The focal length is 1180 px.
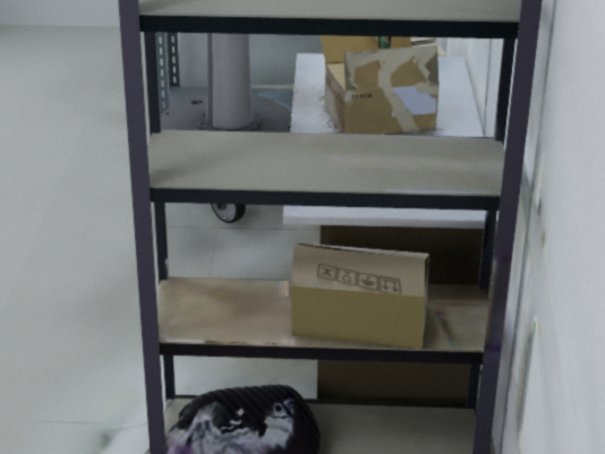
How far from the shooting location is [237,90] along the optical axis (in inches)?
176.27

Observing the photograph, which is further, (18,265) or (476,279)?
(18,265)

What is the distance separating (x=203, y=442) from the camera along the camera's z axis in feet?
10.422

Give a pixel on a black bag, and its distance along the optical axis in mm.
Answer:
(282,445), 3159 mm

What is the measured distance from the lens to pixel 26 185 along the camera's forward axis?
488.2 cm

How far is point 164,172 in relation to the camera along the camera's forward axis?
9.343 feet

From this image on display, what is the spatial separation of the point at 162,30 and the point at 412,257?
88.0 centimetres

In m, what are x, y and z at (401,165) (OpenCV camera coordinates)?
(0.243, -0.150, 2.891)

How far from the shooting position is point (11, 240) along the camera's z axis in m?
4.488

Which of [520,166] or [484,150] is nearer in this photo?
[520,166]

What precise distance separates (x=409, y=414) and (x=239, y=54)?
164.9cm

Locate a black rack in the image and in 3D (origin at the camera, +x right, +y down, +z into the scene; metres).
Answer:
[456, 436], at (0.435, 0.593, 3.336)

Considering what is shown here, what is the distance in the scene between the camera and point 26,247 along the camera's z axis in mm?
4445

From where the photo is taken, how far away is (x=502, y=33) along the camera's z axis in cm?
257.2

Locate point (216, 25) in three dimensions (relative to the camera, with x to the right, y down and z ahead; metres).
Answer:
(-0.188, -0.443, 2.585)

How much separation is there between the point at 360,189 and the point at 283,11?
46.7 cm

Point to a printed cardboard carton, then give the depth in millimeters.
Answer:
[321, 301], 2972 millimeters

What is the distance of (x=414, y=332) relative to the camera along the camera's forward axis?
9.753 feet

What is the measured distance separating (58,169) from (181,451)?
2.146m

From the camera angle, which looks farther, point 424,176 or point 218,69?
point 218,69
